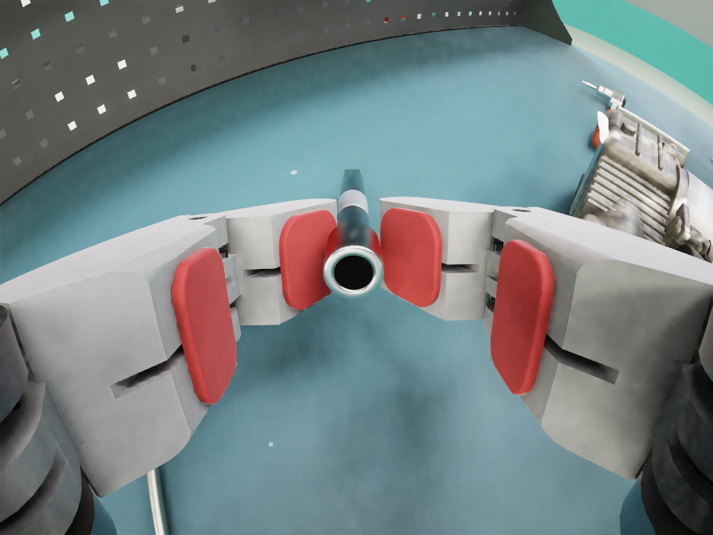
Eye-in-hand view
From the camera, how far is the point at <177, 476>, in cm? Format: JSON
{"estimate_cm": 11.9}

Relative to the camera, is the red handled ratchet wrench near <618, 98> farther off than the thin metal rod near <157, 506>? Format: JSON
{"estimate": true}

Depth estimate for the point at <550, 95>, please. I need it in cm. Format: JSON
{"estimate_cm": 35.7}

